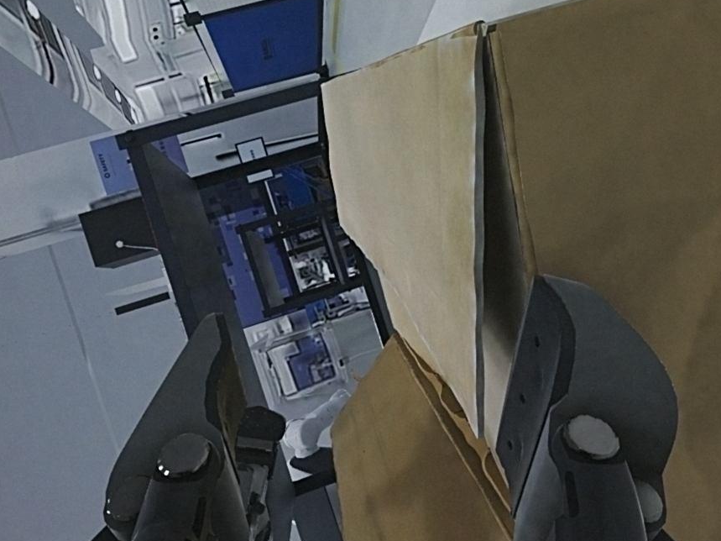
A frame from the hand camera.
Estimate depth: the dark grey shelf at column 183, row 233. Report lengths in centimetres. 91.5
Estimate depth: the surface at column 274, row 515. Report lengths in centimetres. 90.7
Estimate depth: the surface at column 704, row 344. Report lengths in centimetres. 14.7
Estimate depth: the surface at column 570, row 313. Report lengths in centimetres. 8.7
